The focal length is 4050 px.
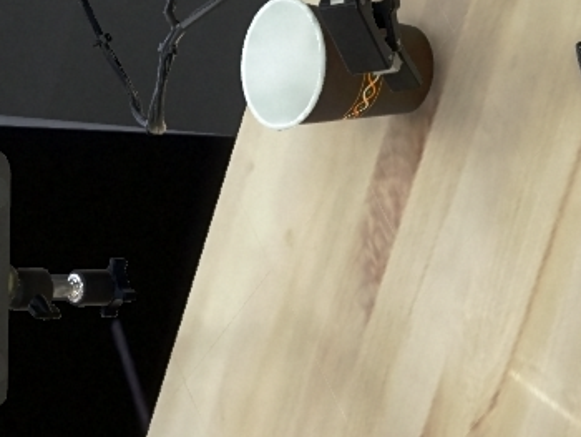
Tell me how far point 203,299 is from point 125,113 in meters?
1.598

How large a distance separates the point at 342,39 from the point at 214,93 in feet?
6.217

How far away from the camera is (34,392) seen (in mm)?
4163

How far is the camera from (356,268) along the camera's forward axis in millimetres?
2786

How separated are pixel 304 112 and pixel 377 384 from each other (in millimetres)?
216

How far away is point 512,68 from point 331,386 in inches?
11.12

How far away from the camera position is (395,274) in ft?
9.028

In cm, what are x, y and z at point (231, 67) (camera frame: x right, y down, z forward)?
(-6.3, -16.3, 435.4)

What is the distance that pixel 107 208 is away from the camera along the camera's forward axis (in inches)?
165.99

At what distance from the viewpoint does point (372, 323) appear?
277.0 cm

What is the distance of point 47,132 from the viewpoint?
4169 mm

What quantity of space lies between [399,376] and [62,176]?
4.839 feet

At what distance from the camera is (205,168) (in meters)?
4.294

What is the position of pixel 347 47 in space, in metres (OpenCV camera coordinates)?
(0.035, -0.105, 2.489)

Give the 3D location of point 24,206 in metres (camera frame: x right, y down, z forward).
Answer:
(-0.274, -0.012, 4.152)

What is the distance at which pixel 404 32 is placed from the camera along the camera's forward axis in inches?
107.03

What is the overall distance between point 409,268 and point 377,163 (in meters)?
0.080

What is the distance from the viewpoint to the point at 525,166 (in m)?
2.650
